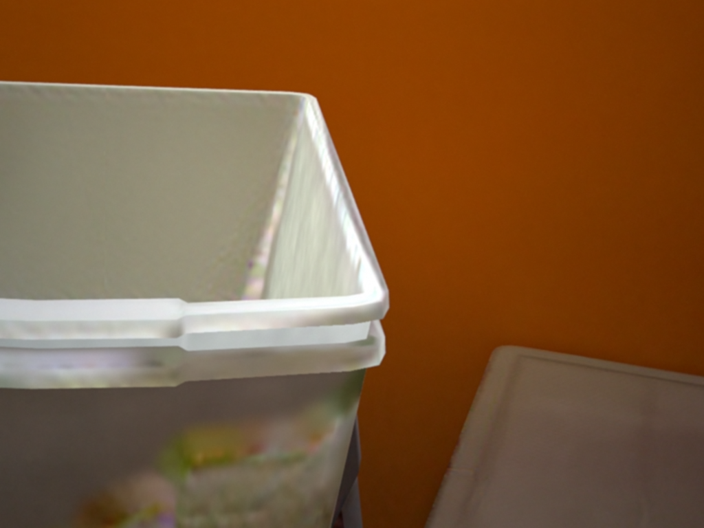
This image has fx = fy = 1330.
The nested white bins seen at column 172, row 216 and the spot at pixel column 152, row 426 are 31.7 centimetres apart.
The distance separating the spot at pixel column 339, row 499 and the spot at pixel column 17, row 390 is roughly 30.9 centimetres.
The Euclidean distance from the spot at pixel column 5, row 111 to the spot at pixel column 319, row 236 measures 22.9 centimetres.
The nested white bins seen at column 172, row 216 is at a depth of 75.7 centimetres.
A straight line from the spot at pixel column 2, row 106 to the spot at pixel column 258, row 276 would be 17.2 centimetres long.
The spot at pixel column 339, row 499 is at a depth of 71.7 centimetres.
